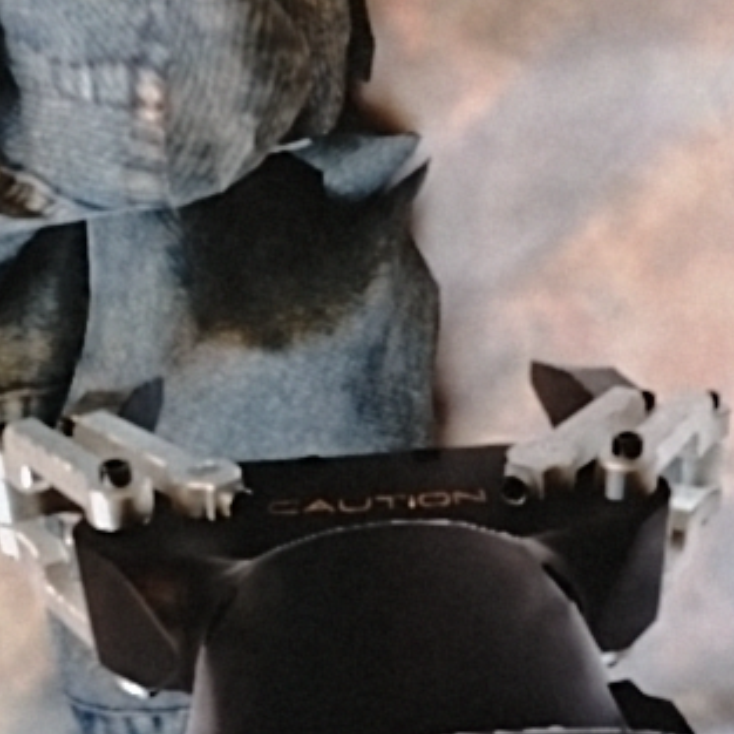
measured depth of the spot at (345, 470) = 14.1 cm
range to the spot at (249, 615) = 8.7 cm
nearer the camera, the spot at (685, 533) or the spot at (357, 73) = the spot at (685, 533)
the spot at (345, 470) / the spot at (685, 533) distance = 6.8 cm
camera distance difference the spot at (266, 320) vs the spot at (432, 636) = 17.0 cm
depth reading for the spot at (123, 249) = 23.5 cm
